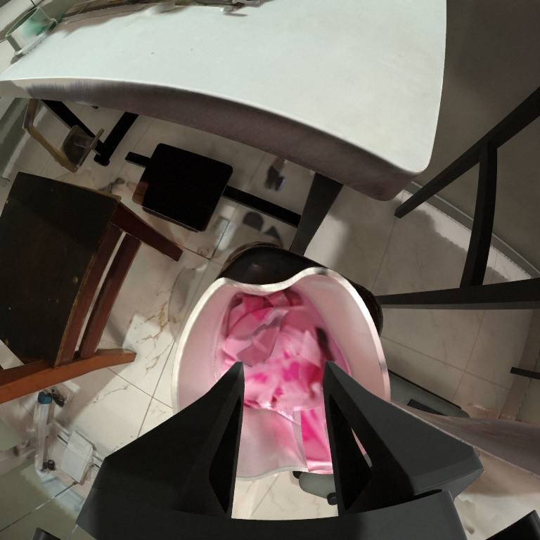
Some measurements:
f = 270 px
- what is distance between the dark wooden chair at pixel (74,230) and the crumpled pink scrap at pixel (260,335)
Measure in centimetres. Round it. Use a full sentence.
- The distance separating the dark wooden chair at pixel (74,230) and the crumpled pink scrap at pixel (260,335) is roughly 46 cm.
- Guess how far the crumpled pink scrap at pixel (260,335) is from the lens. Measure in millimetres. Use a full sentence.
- From where the picture was taken, the crumpled pink scrap at pixel (260,335) is about 306 mm away.
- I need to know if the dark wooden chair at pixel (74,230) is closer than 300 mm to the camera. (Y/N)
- N
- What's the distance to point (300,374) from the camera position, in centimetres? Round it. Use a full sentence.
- Point (300,374) is at a depth of 28 cm.
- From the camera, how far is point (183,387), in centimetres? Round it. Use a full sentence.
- The camera sees point (183,387) at a depth of 19 cm.
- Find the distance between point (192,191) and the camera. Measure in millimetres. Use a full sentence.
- Point (192,191) lies at roughly 840 mm from the camera.
